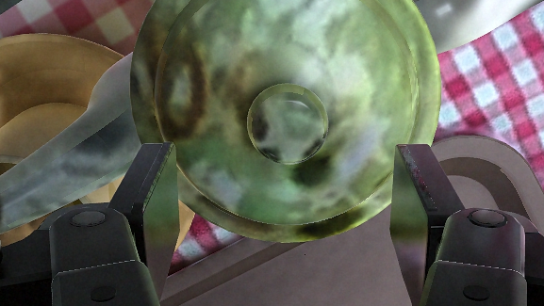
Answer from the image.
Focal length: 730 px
| closest to lens, the surface at column 269, row 132 or the surface at column 499, row 11 | The surface at column 269, row 132 |
| closest to lens, the surface at column 428, row 47 or the surface at column 491, row 102 | The surface at column 428, row 47 |
| closest to lens, the surface at column 259, row 268 or the surface at column 285, row 152 | The surface at column 285, row 152 |
| the surface at column 492, row 66 distance to camera | 15.9 in |
| 3D distance between the surface at column 499, row 11 and the surface at column 492, row 66 | 6.7 in |
| range the surface at column 259, row 268 to the surface at column 269, row 132 | 10.2 in |
